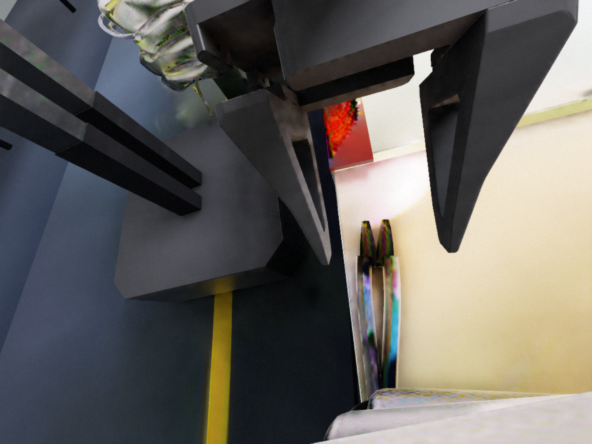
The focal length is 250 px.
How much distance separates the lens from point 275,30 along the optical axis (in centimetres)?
7.2

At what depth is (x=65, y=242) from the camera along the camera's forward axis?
4.486ft

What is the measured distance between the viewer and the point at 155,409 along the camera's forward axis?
2.852 ft

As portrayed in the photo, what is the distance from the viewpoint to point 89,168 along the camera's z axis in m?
0.55

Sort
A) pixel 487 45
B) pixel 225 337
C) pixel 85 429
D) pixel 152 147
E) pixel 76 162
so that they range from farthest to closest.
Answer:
1. pixel 85 429
2. pixel 225 337
3. pixel 152 147
4. pixel 76 162
5. pixel 487 45

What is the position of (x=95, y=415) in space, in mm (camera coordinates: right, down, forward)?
(-763, 739, 938)

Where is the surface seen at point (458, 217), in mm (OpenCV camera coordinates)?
(60, -2, 90)

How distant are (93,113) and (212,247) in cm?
41.2

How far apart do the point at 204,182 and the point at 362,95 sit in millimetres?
787

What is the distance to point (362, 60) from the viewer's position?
0.07 metres

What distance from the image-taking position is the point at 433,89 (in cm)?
10.0

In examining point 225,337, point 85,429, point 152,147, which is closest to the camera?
point 152,147

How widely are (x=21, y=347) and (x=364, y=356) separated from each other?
1818mm

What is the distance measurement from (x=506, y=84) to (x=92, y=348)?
1470mm

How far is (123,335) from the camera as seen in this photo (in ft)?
3.35

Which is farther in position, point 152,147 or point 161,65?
point 161,65

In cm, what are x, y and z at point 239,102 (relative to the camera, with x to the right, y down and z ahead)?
(-1.8, -3.8, 7.7)

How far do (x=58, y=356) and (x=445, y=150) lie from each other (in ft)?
5.36

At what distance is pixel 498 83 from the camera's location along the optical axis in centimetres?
6.4

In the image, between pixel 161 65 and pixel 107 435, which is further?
pixel 107 435

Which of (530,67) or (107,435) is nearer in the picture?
(530,67)

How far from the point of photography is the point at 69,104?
511 millimetres
